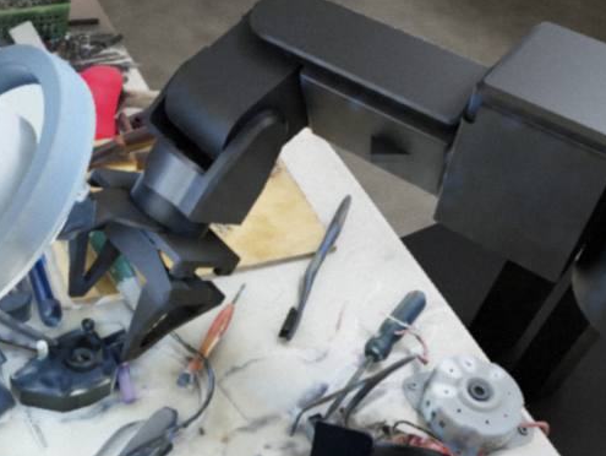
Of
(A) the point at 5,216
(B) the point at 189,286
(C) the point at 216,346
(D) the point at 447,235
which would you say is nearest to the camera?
(A) the point at 5,216

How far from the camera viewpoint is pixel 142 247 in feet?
1.559

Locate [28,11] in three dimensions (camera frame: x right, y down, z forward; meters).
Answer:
(-0.381, -0.300, 1.042)

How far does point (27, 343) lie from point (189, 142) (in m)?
0.193

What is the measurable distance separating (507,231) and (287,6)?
186 mm

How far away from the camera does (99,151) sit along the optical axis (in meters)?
0.694

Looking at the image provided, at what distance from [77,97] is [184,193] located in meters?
0.151

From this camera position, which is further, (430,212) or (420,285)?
(430,212)

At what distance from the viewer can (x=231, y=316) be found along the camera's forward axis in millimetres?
611

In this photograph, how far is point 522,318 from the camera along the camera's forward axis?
117.3cm

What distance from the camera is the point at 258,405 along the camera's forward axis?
0.566 m

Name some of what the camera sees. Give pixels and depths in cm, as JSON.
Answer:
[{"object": "grey motor end cover", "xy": [464, 429], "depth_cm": 56.2}]

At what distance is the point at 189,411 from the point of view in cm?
55.0

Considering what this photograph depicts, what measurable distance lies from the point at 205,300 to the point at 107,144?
271 millimetres

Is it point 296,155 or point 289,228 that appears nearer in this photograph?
point 289,228

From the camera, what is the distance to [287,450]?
54.3 centimetres

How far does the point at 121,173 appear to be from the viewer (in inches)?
20.43

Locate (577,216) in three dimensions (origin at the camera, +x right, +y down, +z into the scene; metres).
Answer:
(0.134, -0.005, 0.383)
